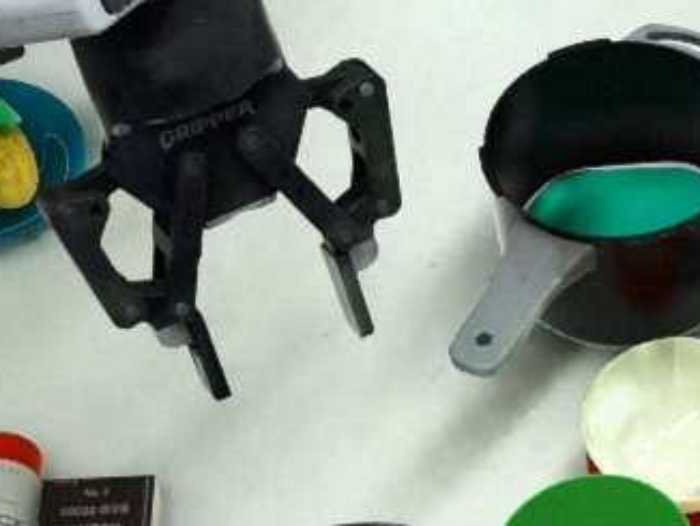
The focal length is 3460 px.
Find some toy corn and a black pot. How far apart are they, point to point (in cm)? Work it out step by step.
Toy corn: at (1, 170), depth ≈ 153.9 cm
Black pot: at (580, 273), depth ≈ 143.4 cm
Difference across the image ≈ 26.0 cm
Depth difference = 153.9 - 143.4 = 10.5 cm
Total distance = √(difference across the image² + depth difference²) = √(26.0² + 10.5²) = 28.0 cm
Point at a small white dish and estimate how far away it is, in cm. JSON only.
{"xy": [694, 417], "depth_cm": 144.6}
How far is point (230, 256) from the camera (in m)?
1.545
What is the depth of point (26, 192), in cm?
154.3
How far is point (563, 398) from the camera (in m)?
1.476
